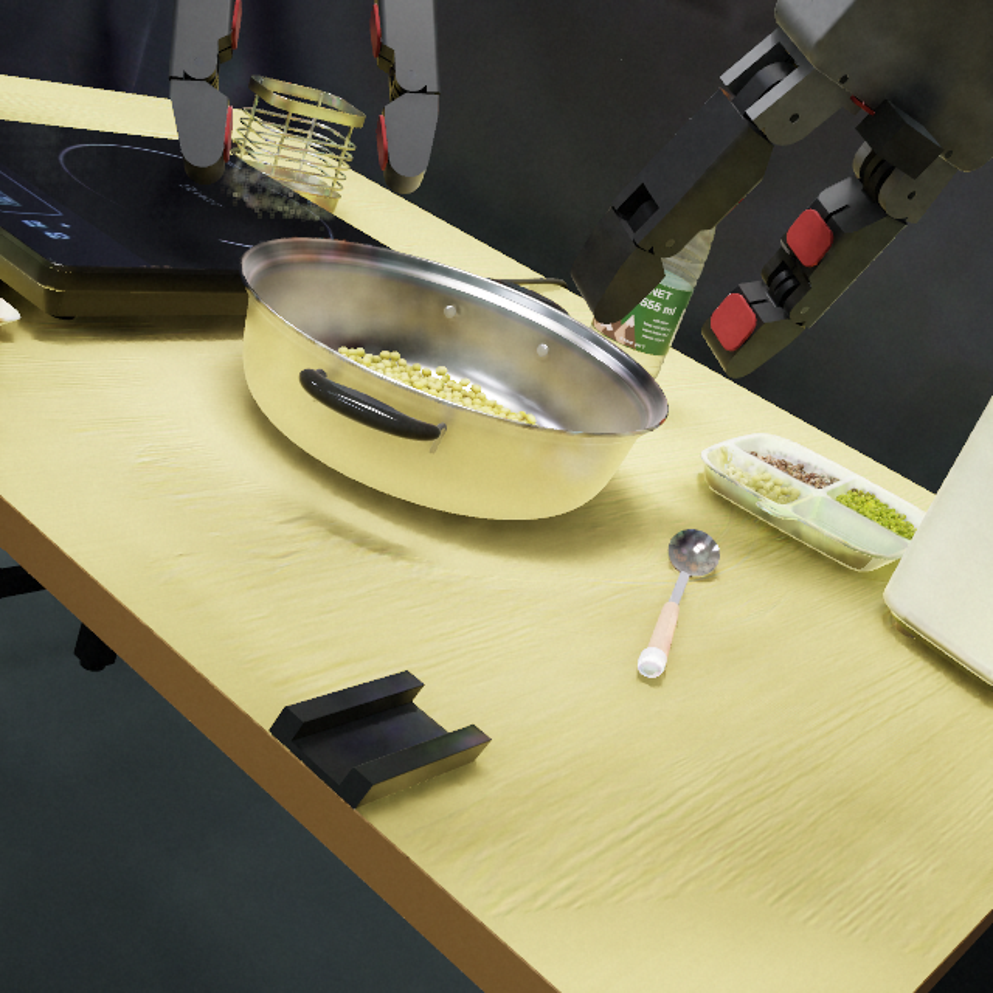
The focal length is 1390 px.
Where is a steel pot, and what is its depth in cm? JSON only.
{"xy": [345, 408], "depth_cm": 69.7}
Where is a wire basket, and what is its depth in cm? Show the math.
Position in the image: (348, 114)
Edge pixels: (244, 127), (351, 159)
Size in the image = √((351 − 244)² + (159 − 127)²) = 112 px
Real size ≈ 10.6 cm
Depth = focal length × real size ÷ size in the image = 1390 × 10.6 ÷ 112 = 131.6 cm
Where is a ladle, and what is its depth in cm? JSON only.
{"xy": [705, 553], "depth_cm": 86.6}
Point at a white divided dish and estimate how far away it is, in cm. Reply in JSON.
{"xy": [843, 534], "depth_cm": 100.3}
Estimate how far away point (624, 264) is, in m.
0.79
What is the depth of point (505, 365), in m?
0.98
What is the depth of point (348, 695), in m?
0.57
